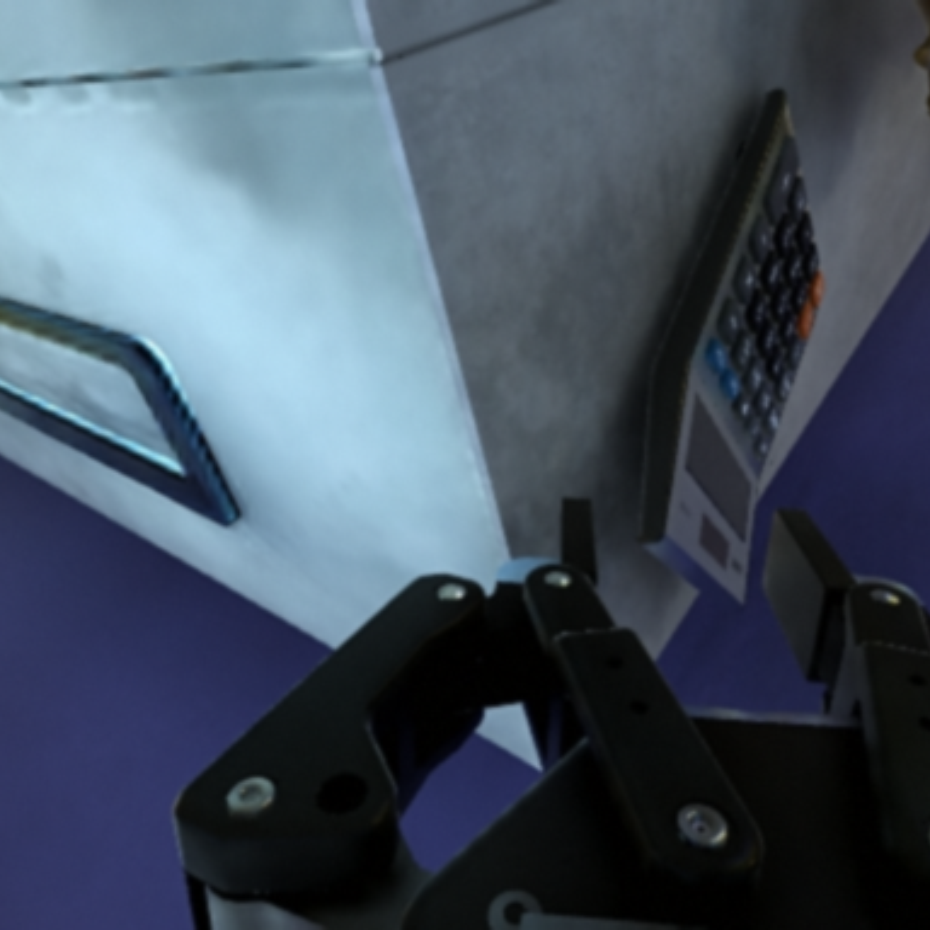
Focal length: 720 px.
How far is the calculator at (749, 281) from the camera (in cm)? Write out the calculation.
Real span ≈ 14.0 cm
Edges: (676, 573), (790, 121)
Span in the image = √((790 − 676)² + (573 − 121)²) = 466 px
Depth = focal length × real span ÷ span in the image = 720 × 14.0 ÷ 466 = 21.6 cm
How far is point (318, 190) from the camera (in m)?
0.135
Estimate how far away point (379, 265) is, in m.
0.138
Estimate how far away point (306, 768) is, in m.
0.082
